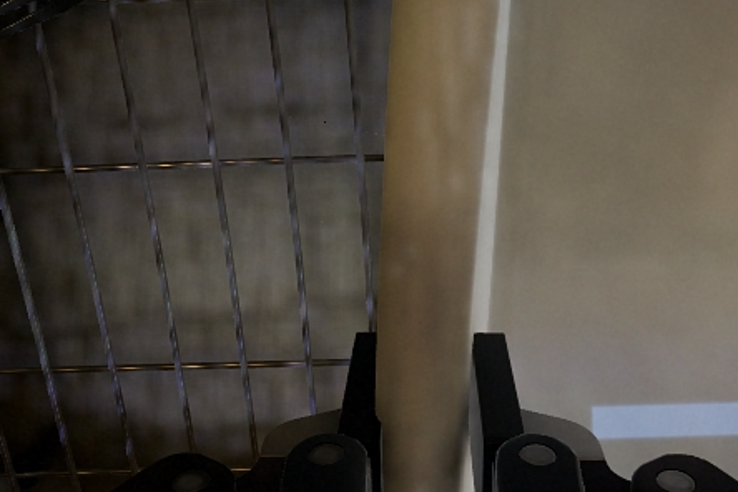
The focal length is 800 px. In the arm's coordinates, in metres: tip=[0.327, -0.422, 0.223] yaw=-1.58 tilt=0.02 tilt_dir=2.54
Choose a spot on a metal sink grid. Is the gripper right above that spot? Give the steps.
Metal sink grid: at (22, 466)
Where the gripper would land: (433, 168)
Offset right in the image ≈ -0.180 m
Offset up in the image ≈ -0.138 m
Image right, in the arm's axes = (cos(yaw), sin(yaw)) = (cos(-1.58), sin(-1.58)) = (-0.009, -1.000)
Image up, in the arm's axes = (-sin(yaw), cos(yaw)) = (1.000, -0.009)
Move = offset right × image right + offset up × image up = -0.180 × (-0.009, -1.000) + (-0.138) × (1.000, -0.009) = (-0.136, 0.181) m
Target = tip + move = (0.327, -0.422) + (-0.136, 0.181) = (0.191, -0.241) m
Distance to move = √((-0.136)² + 0.181²) = 0.226 m
Lined up (within 0.02 m)? 0.226 ≥ 0.02, so no
